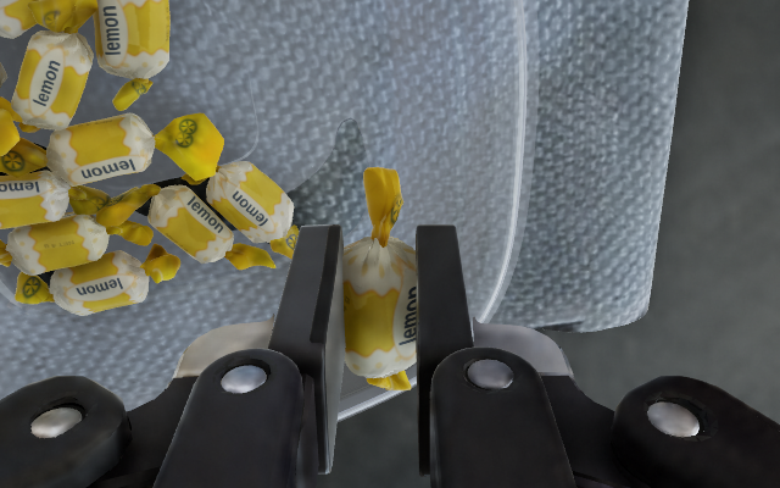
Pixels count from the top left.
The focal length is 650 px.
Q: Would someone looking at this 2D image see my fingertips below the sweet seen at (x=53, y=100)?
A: yes
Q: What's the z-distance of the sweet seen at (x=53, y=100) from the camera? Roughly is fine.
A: 6 inches
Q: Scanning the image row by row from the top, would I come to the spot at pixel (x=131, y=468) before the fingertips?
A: no
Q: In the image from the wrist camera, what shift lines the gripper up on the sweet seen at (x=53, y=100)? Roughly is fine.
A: 3 inches left, 1 inch up
